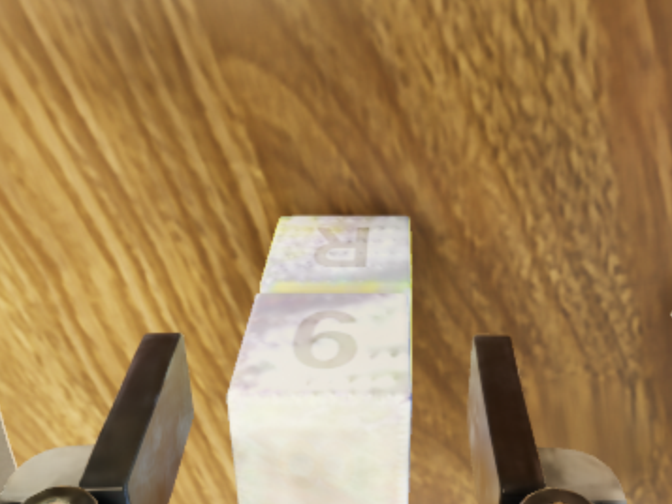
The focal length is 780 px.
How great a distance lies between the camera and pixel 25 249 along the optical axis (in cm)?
18.6

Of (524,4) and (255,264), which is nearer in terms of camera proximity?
(524,4)

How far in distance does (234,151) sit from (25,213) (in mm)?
52

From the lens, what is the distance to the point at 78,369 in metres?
0.204

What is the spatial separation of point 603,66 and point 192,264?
0.101 metres

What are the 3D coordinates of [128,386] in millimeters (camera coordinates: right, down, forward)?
(-34, 22, 133)

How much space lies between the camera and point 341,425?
0.127 m

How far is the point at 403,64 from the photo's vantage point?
157 mm

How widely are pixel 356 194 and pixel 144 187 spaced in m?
0.047

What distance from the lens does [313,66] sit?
0.158m

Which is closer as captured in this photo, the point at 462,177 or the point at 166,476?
the point at 166,476

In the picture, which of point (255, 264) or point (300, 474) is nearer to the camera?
point (300, 474)

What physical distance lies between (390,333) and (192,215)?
6.3cm

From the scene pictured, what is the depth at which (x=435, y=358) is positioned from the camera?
0.195 m

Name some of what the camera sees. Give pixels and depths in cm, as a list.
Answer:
- block (362, 258): 15.8 cm

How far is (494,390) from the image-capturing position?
0.129 metres

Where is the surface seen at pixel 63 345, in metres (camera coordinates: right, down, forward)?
(-0.068, 0.023, 0.200)

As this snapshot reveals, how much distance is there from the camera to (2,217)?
0.597 feet
